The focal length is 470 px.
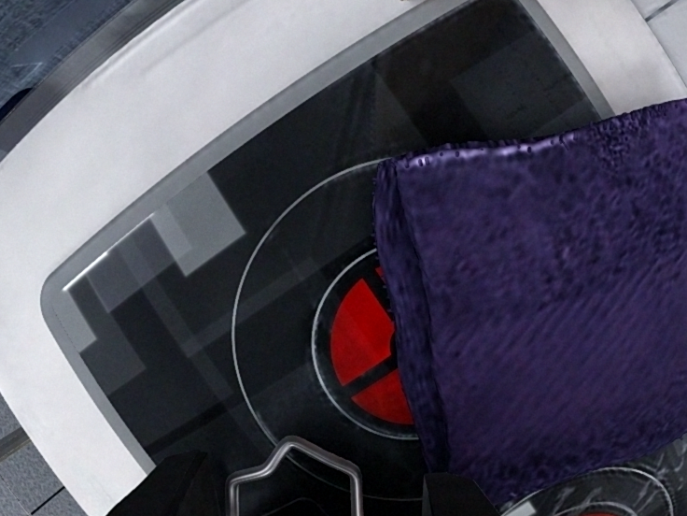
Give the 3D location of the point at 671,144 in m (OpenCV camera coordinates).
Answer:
(0.095, -0.032, 0.109)

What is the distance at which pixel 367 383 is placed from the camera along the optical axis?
0.439 ft

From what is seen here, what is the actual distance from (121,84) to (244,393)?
0.11m

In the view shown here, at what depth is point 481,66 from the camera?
0.408 ft

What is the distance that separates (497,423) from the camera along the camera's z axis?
4.67 inches

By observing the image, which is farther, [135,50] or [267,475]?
[135,50]

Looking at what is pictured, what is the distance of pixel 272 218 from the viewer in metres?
0.13

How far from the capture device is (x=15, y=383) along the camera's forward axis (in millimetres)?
146

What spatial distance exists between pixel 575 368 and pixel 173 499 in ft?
0.35

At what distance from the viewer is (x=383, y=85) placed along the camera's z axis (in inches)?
4.97

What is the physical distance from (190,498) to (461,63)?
135 mm

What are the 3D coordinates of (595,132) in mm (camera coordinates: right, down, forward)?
(68, -34, 111)

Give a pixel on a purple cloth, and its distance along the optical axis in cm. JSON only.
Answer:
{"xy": [601, 262], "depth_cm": 11.3}

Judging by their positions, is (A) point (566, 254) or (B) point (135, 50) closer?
(A) point (566, 254)

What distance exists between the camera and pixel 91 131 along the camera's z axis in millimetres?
136

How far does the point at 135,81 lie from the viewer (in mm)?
134

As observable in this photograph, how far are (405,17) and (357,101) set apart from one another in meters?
0.03
